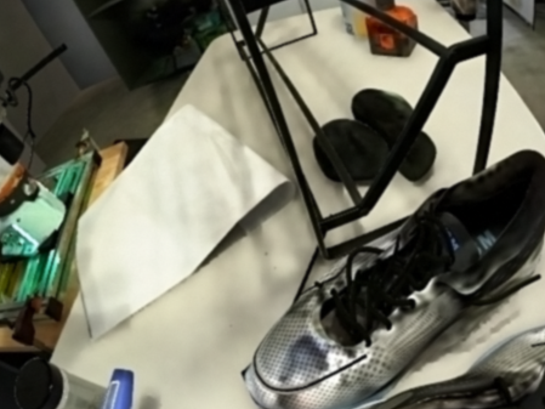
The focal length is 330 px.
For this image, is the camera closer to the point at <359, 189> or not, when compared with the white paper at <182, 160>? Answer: yes
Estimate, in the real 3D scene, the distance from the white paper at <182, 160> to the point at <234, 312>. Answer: about 23.4 cm
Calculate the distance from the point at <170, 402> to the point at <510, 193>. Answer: about 35.3 cm
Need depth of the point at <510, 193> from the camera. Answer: about 24.2 cm
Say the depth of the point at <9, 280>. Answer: about 62.0 cm
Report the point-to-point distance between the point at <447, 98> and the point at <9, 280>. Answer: about 97.1 cm
